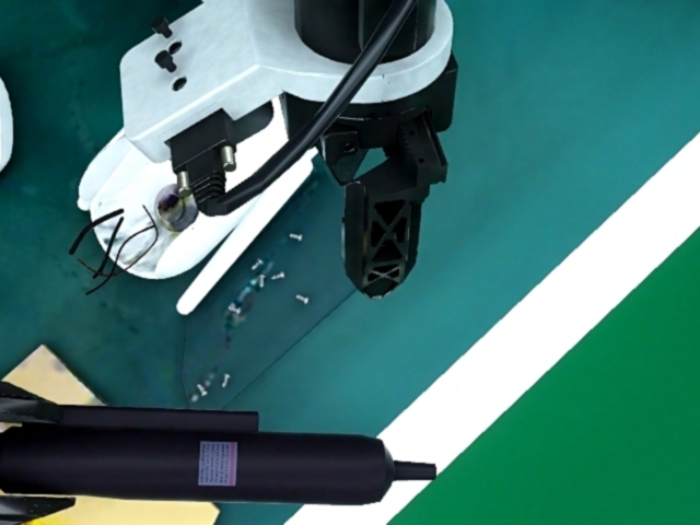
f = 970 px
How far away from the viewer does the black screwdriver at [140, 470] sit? Close to 44.1 cm.
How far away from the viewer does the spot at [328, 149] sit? Close to 34.5 cm.
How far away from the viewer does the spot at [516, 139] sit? Close to 58.0 cm.
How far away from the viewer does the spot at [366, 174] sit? Close to 34.5 cm.
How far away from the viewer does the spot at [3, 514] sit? Close to 42.0 cm.
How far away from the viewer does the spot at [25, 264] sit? Close to 57.3 cm.
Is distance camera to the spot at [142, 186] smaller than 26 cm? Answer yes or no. no
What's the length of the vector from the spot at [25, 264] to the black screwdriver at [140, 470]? It comes to 18.9 cm.
